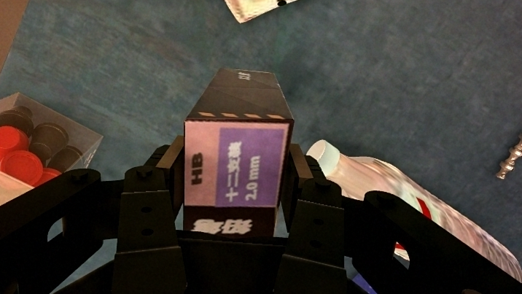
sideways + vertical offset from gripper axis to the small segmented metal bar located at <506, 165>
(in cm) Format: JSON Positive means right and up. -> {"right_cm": 25.5, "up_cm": -7.7}
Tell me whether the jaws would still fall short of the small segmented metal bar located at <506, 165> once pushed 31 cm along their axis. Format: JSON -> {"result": false}
